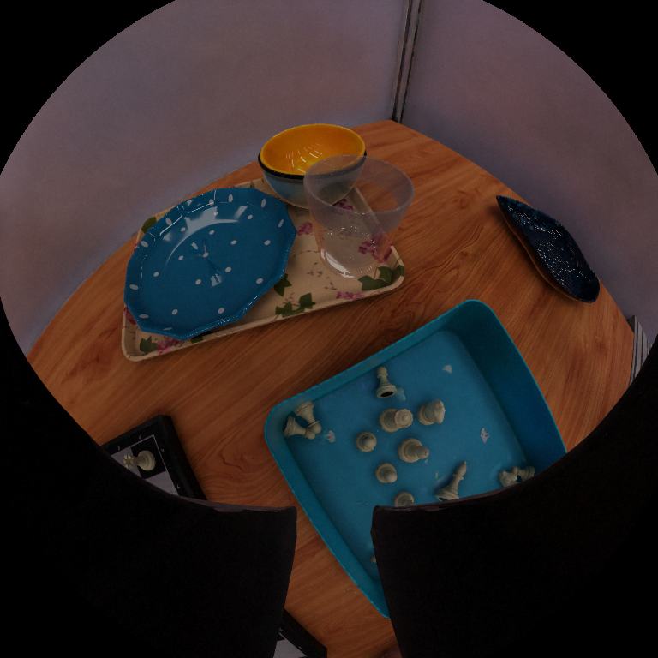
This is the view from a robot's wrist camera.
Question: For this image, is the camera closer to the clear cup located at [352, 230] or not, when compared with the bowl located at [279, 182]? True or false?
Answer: True

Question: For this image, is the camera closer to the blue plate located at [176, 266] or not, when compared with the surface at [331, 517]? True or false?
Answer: False

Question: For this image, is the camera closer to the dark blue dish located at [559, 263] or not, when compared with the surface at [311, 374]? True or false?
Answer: False

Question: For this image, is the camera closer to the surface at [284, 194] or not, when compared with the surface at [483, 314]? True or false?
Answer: False

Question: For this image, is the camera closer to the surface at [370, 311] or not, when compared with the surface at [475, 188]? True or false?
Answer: True

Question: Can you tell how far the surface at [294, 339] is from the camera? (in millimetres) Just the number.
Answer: 217

